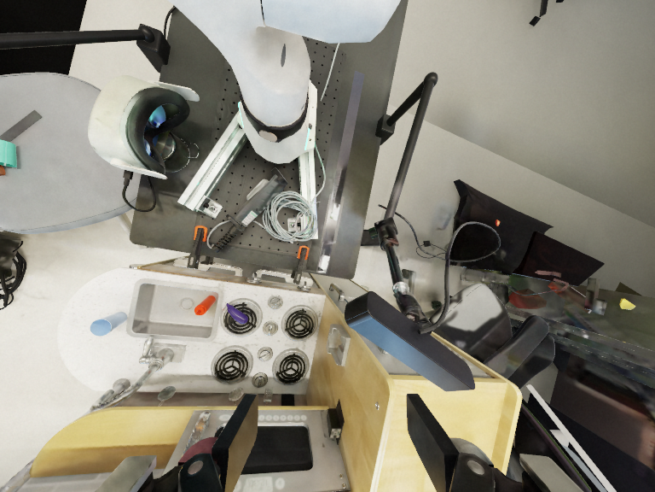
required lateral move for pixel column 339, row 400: right
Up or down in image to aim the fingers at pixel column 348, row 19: up
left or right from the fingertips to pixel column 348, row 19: right
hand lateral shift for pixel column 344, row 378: right 4 cm
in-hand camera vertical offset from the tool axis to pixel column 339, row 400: down 25 cm
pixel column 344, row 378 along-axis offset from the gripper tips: 35 cm
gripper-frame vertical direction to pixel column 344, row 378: down
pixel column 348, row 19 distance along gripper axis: 4 cm
